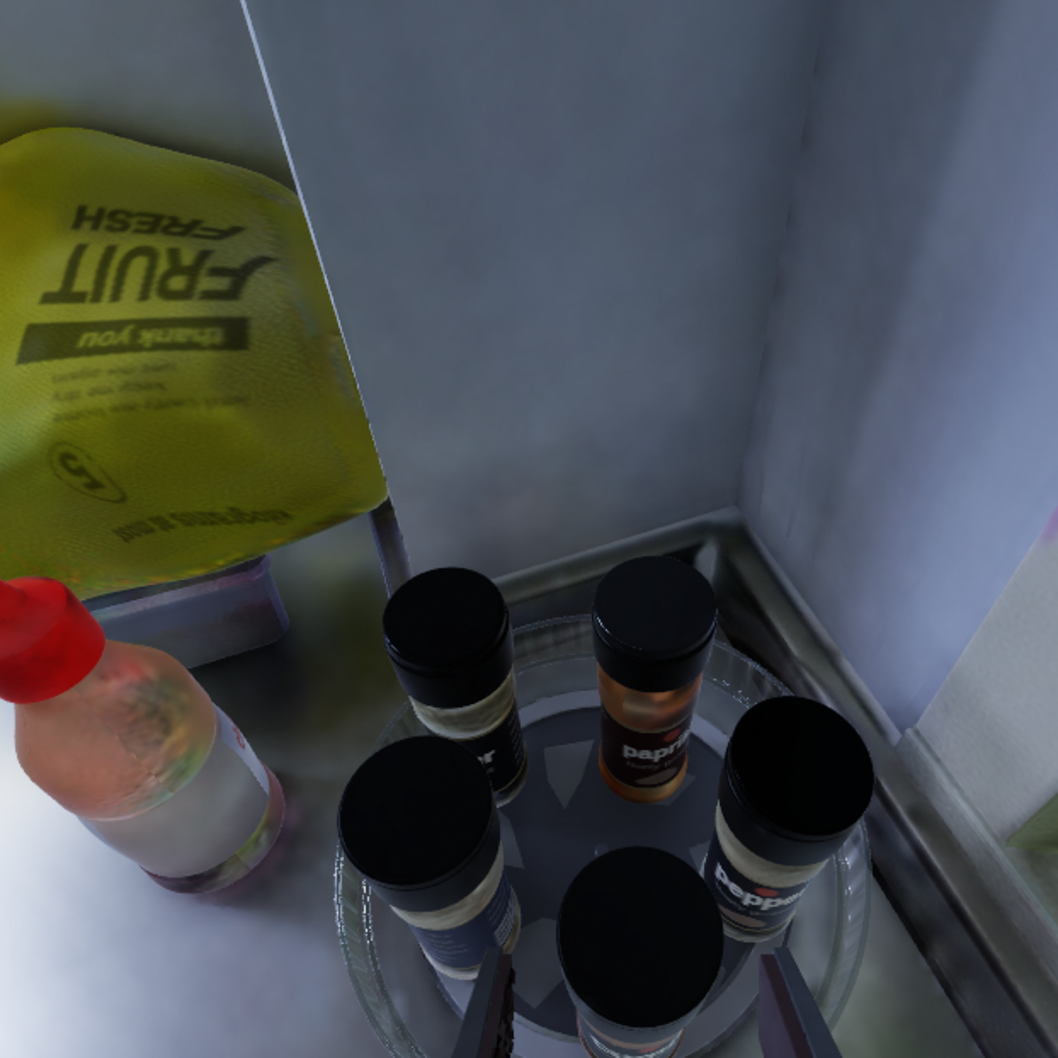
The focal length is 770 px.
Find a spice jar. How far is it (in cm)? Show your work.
Pixel: (422, 608)
Edge pixels: (385, 639), (503, 600)
Span in the image = √((503 − 385)² + (639 − 600)²) = 124 px
Real span ≈ 3.9 cm
Distance = focal length × real span ÷ span in the image = 770 × 3.9 ÷ 124 = 24.2 cm
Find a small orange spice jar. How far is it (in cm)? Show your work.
Pixel: (643, 596)
Edge pixels: (593, 608), (715, 608)
Span in the image = 715 − 593 = 122 px
Real span ≈ 3.9 cm
Distance = focal length × real span ÷ span in the image = 770 × 3.9 ÷ 122 = 24.6 cm
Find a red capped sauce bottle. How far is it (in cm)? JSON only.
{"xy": [116, 728], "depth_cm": 23.6}
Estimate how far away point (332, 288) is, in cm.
23.7
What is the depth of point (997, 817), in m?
0.262
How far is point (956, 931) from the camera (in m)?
0.273
